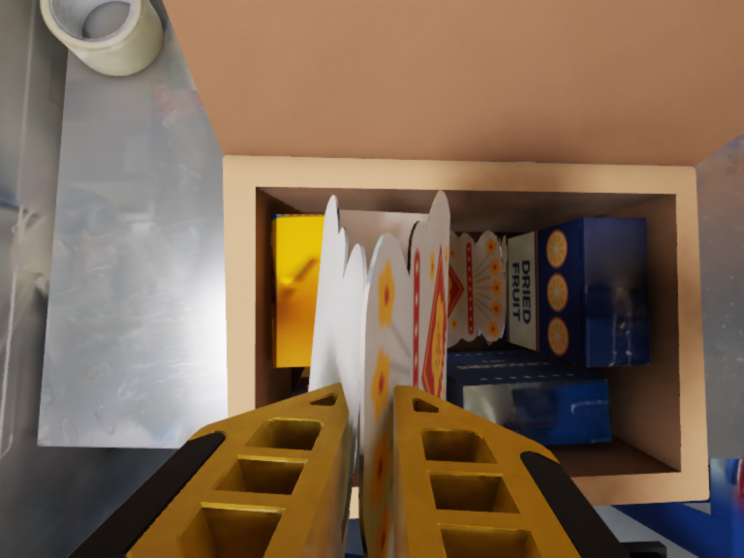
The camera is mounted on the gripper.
**Question:** Please say if the dark blue carton at column 560, row 268 is on the left or right of the tool.
**Answer:** From what I can see, right.

**Question:** If the hand keeps moving straight where it points, how far until the fingertips are level with the dark blue carton at column 560, row 268?
**Answer:** The dark blue carton at column 560, row 268 is 22.0 cm ahead.

